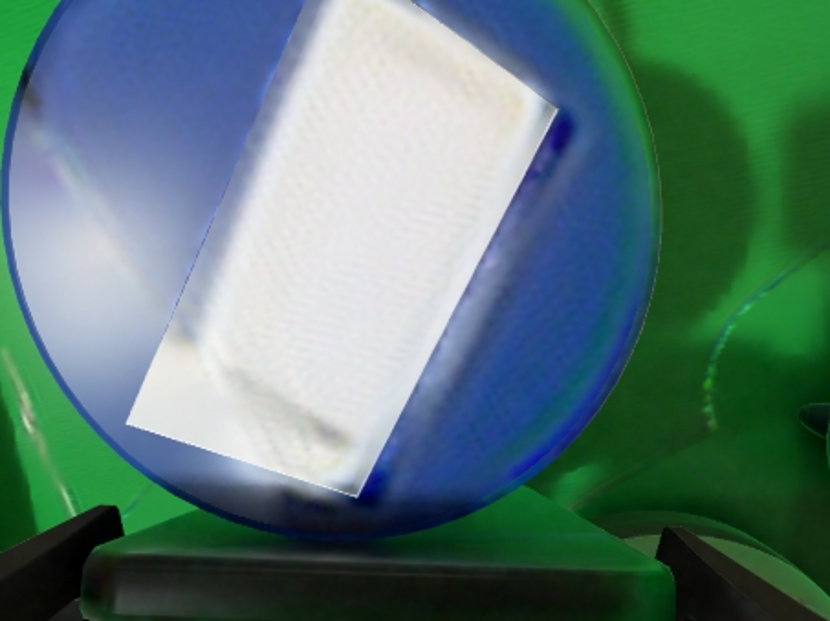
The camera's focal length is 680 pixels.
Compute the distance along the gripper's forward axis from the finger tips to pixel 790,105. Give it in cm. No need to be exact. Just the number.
16
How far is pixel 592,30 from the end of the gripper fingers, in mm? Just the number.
82
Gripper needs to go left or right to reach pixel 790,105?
right
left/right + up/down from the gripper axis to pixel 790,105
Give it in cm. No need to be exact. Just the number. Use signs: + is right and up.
13, 5
